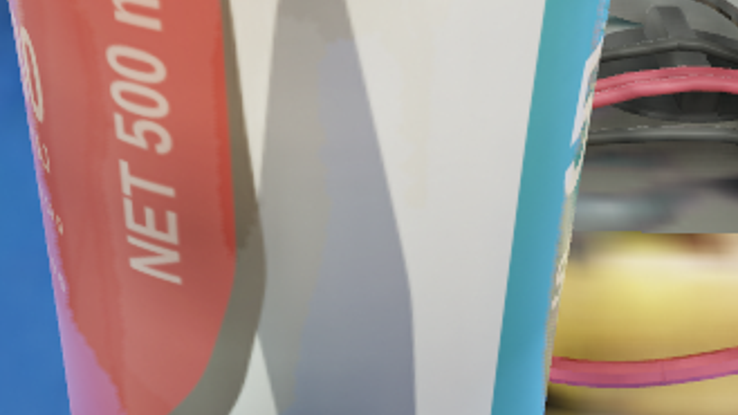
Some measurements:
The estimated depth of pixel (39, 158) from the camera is 14.5 centimeters.
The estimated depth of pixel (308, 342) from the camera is 13.7 centimeters.
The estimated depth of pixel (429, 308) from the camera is 13.8 centimeters.
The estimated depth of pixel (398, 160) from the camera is 12.7 centimeters.
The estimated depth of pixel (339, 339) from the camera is 13.7 centimeters.
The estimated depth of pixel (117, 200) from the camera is 13.4 centimeters.
